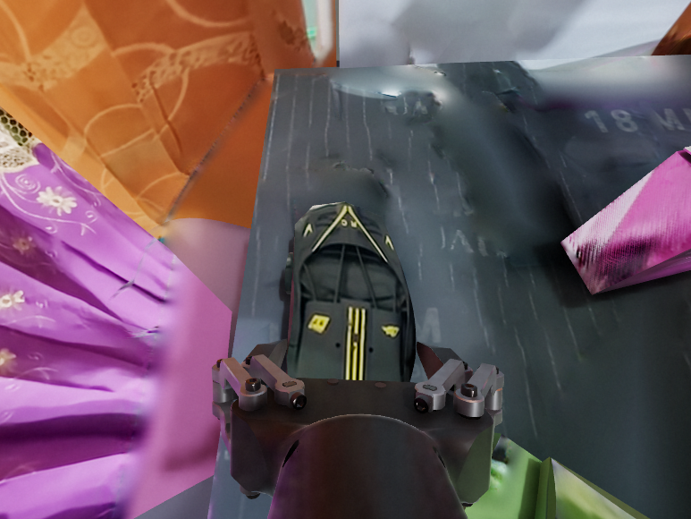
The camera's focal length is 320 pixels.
Query: How far is the spot at pixel column 644, row 254 from me, looking through this camera?
Result: 228 millimetres
Query: Range to the spot at pixel column 597, row 251?
Result: 263 millimetres
Query: is the spot at pixel column 296, row 375 closer than 100 millimetres to the camera
(Y/N)
Result: N
Query: Work out how far the spot at pixel column 657, row 242 is from the camera's viewpoint.
Result: 218 millimetres
Query: Work out how far the spot at pixel column 349, row 281 is from the camera's viewpoint.
Result: 225 millimetres
Query: What depth does the camera see the spot at pixel column 317, row 328 at?
Result: 208 millimetres
Query: Could you estimate how far the spot at pixel column 494, row 463 is from the camera?
Result: 192 millimetres
